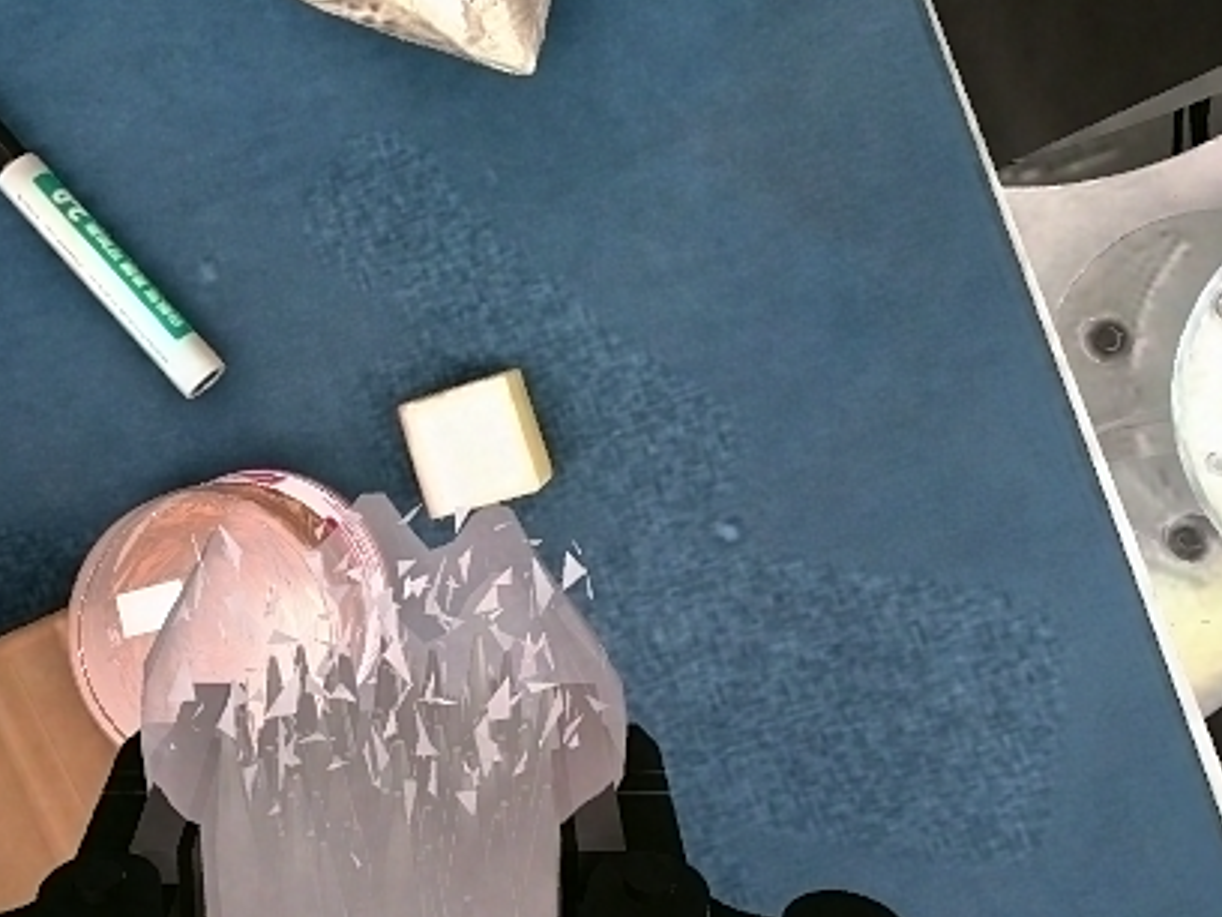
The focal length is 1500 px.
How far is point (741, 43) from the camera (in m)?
0.468
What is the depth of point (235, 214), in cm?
49.8
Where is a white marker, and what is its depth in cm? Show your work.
Location: (133, 295)
Edge pixels: (12, 165), (209, 385)
Apparent size = sqrt((209 - 12)^2 + (385 - 165)^2) = 295 px
Real size: about 9.9 cm
Depth = focal length * real size / apparent size = 1500 * 9.9 / 295 = 50.3 cm
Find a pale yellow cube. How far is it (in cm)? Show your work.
Location: (489, 439)
Edge pixels: (413, 464), (538, 425)
Apparent size = sqrt((538 - 413)^2 + (464 - 425)^2) = 131 px
Real size: about 4.2 cm
Depth = focal length * real size / apparent size = 1500 * 4.2 / 131 = 48.1 cm
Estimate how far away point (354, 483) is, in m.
0.490
